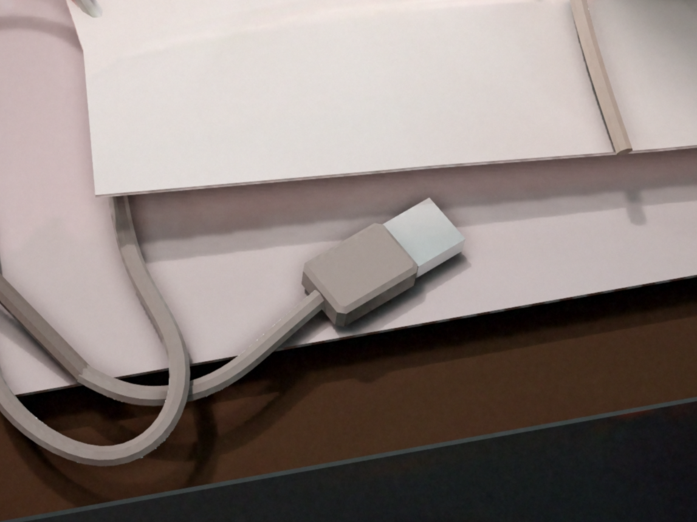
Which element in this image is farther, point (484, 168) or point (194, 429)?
point (484, 168)

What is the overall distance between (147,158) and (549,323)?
91mm

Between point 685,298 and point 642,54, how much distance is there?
0.172ft

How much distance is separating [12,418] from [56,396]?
0.022m

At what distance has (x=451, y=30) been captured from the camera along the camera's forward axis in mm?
391

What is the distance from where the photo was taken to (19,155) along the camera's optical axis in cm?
39.0

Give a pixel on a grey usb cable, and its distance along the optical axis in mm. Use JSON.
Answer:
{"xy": [385, 260], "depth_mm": 374}

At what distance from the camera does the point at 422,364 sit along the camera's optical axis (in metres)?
0.386

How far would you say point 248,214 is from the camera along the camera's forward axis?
15.23 inches

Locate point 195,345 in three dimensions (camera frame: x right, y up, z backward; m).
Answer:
(-0.030, -0.016, -0.370)

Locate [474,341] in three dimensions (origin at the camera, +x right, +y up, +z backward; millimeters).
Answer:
(26, -17, -390)

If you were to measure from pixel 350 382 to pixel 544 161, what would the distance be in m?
0.064

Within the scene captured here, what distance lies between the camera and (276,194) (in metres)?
0.390

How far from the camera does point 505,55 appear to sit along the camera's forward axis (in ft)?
1.283

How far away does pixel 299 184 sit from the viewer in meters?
0.392

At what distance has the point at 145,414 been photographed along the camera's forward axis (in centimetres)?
37.4
